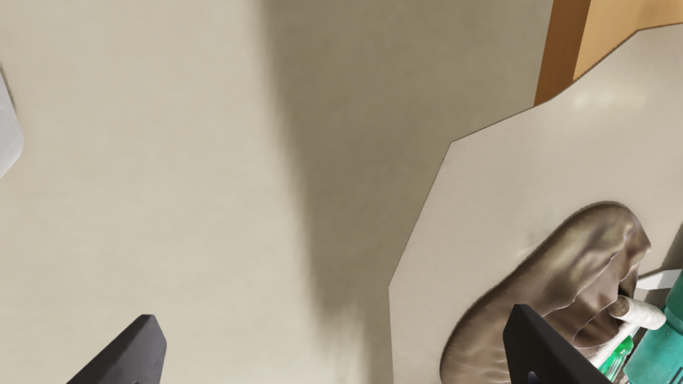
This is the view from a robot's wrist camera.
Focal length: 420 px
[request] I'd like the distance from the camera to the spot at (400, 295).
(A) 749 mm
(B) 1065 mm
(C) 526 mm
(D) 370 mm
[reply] D
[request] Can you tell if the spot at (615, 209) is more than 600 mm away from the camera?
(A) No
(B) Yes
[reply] A
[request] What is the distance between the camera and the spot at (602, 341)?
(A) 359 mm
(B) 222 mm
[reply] A
